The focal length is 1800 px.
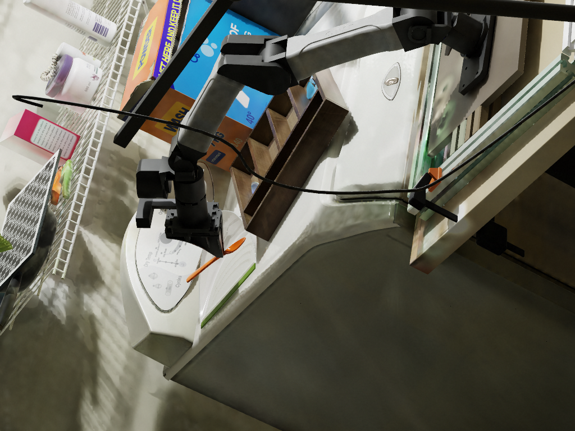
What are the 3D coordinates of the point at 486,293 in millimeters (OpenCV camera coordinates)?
(350, 137, 3154)

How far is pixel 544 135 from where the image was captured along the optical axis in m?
2.751

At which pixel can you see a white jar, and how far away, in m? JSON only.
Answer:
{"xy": [80, 83], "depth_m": 3.740}

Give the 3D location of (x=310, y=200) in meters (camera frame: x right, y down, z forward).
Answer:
(0.040, -0.026, 3.196)

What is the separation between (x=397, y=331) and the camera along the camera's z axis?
129.25 inches

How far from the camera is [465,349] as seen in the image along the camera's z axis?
329.1 cm

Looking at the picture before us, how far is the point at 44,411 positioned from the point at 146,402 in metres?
0.243

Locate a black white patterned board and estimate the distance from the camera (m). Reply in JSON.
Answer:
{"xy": [21, 227], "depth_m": 3.502}

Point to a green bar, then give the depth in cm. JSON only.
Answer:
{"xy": [65, 173], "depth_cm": 358.0}

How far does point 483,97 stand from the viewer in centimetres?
293.1

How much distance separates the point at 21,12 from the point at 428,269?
1.564m

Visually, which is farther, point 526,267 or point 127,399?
point 127,399

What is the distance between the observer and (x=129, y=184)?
405.6cm

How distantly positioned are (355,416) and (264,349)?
258mm

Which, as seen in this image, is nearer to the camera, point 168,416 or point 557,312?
point 557,312

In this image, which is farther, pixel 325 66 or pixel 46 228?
pixel 46 228

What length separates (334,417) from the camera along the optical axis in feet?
11.591

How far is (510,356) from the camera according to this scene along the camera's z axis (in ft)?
10.777

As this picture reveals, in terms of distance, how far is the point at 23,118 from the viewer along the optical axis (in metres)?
3.652

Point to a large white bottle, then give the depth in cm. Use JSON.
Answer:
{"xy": [71, 15], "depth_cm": 381.4}

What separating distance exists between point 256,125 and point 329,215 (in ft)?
1.518
